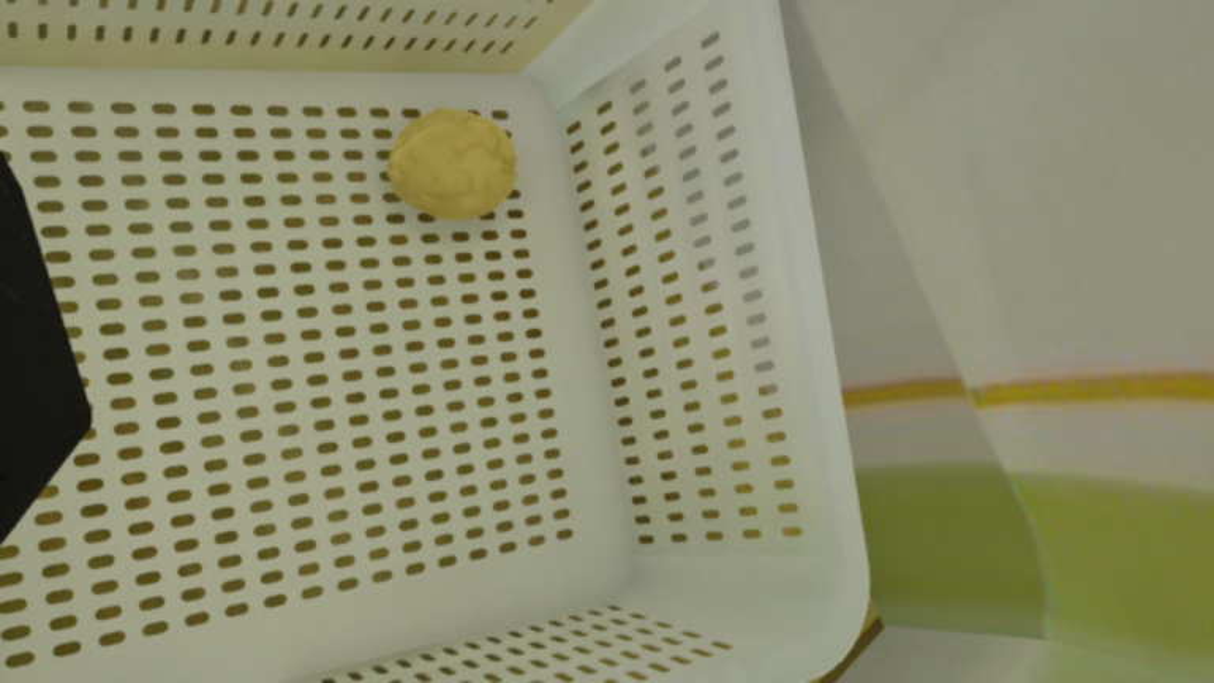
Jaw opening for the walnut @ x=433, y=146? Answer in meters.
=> 0.043 m
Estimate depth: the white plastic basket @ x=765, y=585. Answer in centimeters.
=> 37.8 cm
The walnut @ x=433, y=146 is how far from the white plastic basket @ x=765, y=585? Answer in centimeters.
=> 18.6 cm
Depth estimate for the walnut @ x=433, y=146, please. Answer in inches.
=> 14.3 in
